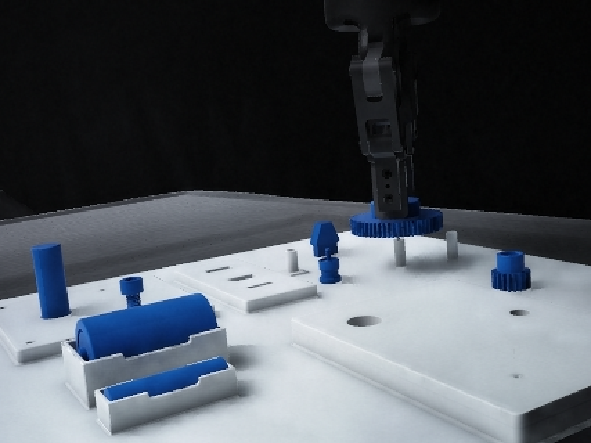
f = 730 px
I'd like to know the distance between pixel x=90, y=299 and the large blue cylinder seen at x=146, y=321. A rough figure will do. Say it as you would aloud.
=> Fifteen centimetres
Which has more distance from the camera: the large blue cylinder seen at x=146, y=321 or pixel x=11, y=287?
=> Pixel x=11, y=287
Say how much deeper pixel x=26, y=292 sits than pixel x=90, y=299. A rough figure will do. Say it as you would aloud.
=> Ten centimetres
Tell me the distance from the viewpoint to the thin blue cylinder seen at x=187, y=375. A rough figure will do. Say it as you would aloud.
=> Thirty centimetres
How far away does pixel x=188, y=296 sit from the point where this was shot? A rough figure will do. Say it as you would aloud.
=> Thirty-four centimetres
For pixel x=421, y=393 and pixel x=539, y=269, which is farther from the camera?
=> Pixel x=539, y=269
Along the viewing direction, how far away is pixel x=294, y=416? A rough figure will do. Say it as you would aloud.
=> Twenty-eight centimetres
